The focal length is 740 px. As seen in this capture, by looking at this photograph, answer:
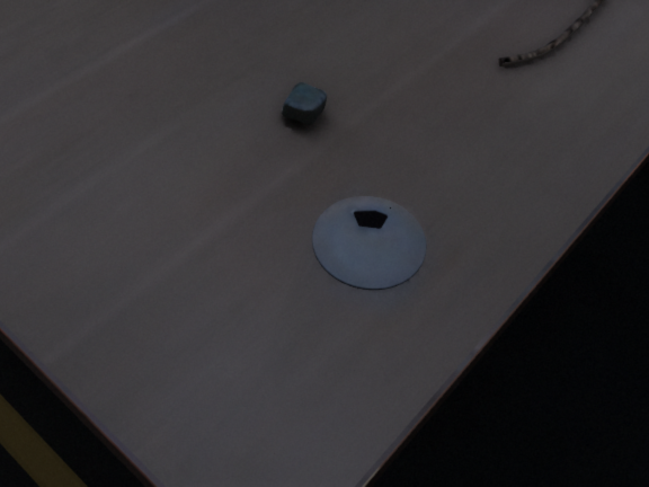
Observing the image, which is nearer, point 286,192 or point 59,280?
point 59,280

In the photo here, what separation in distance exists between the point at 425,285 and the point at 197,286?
14.5 cm

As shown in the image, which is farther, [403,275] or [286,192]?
[286,192]

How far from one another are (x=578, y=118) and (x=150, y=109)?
330mm

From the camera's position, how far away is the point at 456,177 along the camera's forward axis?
534 millimetres

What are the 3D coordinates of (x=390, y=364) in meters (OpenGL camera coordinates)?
(0.039, -0.072, -0.442)

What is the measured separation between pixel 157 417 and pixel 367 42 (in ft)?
1.173

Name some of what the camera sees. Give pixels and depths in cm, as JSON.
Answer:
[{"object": "small rounded block", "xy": [307, 108], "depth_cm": 53.3}, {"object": "round disc", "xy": [397, 239], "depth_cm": 49.5}]

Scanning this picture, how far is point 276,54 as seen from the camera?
1.966 feet

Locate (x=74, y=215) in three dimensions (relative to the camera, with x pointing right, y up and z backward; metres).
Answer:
(-0.165, 0.018, -0.491)

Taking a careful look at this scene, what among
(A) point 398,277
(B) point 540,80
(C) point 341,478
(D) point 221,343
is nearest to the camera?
(C) point 341,478

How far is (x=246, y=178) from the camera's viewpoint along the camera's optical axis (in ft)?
1.706

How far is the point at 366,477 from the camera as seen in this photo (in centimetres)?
40.1

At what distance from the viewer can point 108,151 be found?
0.526 metres

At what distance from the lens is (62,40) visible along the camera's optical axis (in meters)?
0.592

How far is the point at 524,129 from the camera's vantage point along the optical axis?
0.568 metres

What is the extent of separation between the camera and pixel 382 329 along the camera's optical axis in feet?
1.496

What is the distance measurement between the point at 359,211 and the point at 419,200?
45mm
